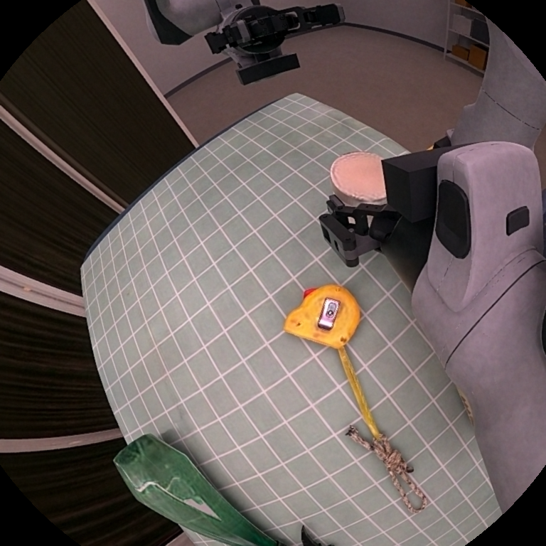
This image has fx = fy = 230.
What is the range offset of point <100, 180> behind the yellow tape measure at <331, 328>?
479 mm
Depth to the green spray bottle at <197, 505>, please.
160 mm
how about point <357, 209>, is it farther than 340 mm from the camera
(Y/N)
N
